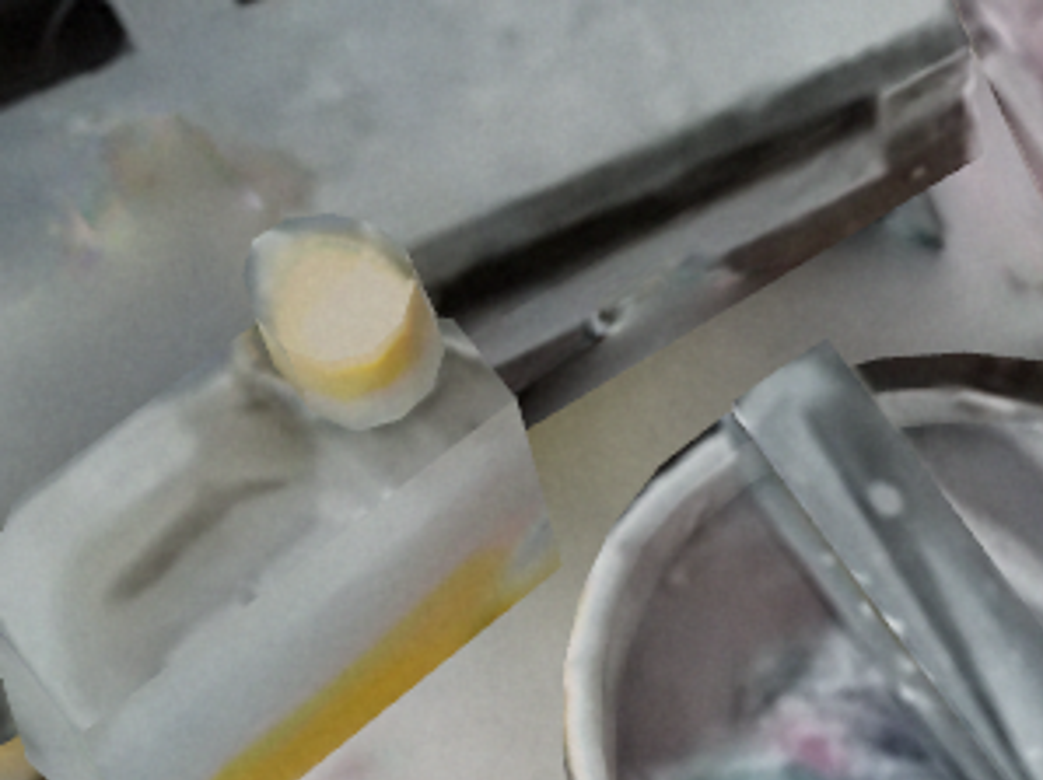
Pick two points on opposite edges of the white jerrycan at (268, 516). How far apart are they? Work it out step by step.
Physical size ≈ 19.2 cm
Endpoints: (14, 723), (475, 349)
Apparent size = √((475 − 14)² + (723 − 349)²) = 594 px
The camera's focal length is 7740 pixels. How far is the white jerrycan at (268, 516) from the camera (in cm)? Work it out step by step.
Distance from the camera = focal length × physical size / apparent size = 7740 × 19.2 / 594 = 250.2 cm
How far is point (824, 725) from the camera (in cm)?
247.0
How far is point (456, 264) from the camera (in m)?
2.619
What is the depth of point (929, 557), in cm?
246.7
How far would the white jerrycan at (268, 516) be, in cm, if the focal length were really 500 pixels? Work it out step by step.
Distance from the camera = focal length × physical size / apparent size = 500 × 19.2 / 594 = 16.2 cm
